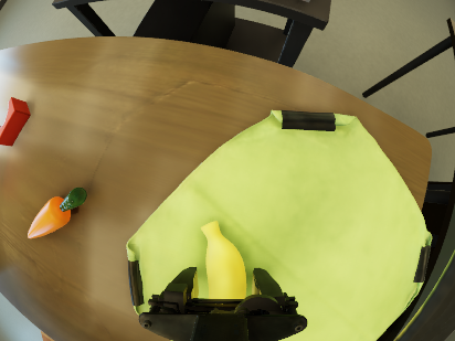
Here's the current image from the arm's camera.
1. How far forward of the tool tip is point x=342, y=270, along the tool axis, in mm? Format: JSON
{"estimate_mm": 10}
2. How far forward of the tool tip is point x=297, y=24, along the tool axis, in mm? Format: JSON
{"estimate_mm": 62}
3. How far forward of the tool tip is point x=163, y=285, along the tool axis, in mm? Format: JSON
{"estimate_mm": 12}
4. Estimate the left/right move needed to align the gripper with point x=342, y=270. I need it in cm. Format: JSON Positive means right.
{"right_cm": 11}
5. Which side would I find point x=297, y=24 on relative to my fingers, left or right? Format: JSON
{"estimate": "right"}
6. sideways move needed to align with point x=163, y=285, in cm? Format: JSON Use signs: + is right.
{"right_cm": -6}
